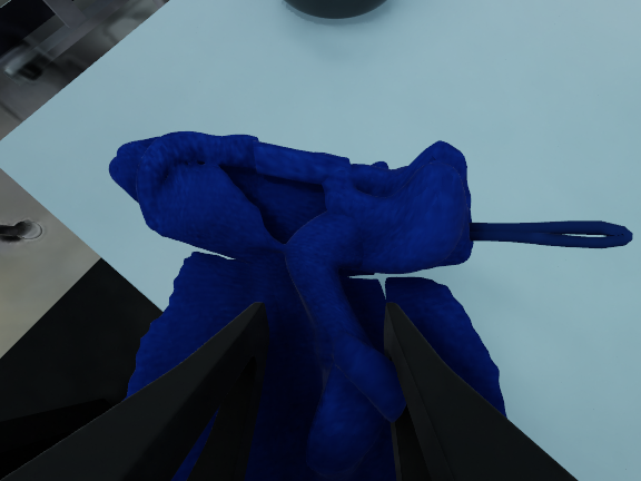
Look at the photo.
Prompt: Tell me how far into the scene the spot at pixel (449, 186) sits, measured from the camera.
Response: 9.1 cm

Prompt: Tell me how far into the scene the spot at pixel (429, 198) sits, measured from the camera.
Response: 9.0 cm

Prompt: Tell me how far into the scene the spot at pixel (499, 393) sits, measured from the camera.
Response: 9.2 cm

Prompt: Tell me how far into the scene the spot at pixel (36, 341) sits, measured from the camera.
Response: 75.2 cm

Prompt: Tell me how far into the scene the spot at pixel (180, 317) sits, measured from the camera.
Response: 11.1 cm

Prompt: Tell me how far into the scene the spot at pixel (82, 339) sits, measured from the camera.
Response: 74.3 cm

Prompt: Please give distance of the spot at pixel (499, 393) from the spot at pixel (429, 198).
Response: 6.0 cm

